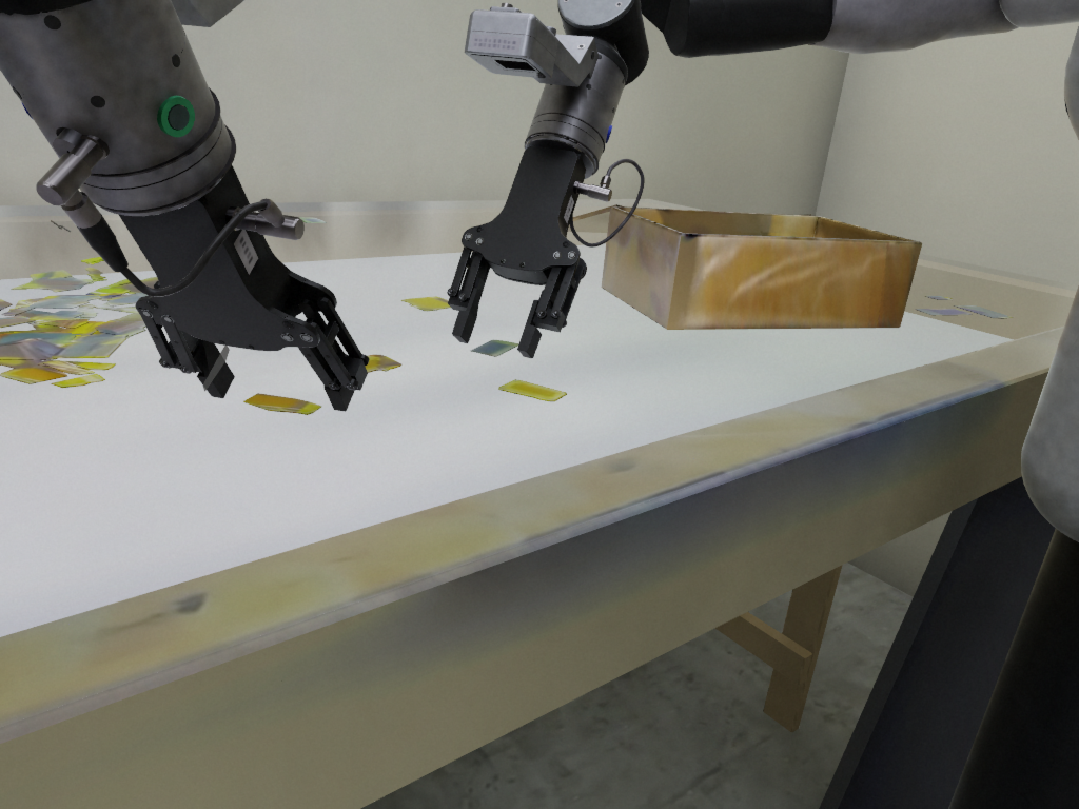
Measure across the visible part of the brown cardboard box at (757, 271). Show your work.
Real size ≈ 27.8 cm
Edge pixels: (603, 266), (913, 278)
Size in pixels = √((913 - 603)² + (278 - 266)²) = 310 px
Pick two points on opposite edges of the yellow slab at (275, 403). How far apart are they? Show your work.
Real size ≈ 4.1 cm
Edge pixels: (246, 399), (318, 409)
Size in pixels = √((318 - 246)² + (409 - 399)²) = 73 px
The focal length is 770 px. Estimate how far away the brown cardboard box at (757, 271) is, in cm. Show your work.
Distance from the camera = focal length × real size / size in pixels = 770 × 27.8 / 310 = 69.1 cm
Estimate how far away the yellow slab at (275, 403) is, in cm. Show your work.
Distance from the camera = focal length × real size / size in pixels = 770 × 4.1 / 73 = 43.2 cm
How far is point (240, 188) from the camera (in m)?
0.313
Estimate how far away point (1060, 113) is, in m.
1.532
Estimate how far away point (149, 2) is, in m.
0.236
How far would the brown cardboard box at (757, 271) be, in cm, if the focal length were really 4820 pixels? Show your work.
Distance from the camera = focal length × real size / size in pixels = 4820 × 27.8 / 310 = 432.2 cm
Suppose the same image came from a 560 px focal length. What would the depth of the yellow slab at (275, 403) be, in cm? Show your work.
Distance from the camera = focal length × real size / size in pixels = 560 × 4.1 / 73 = 31.5 cm
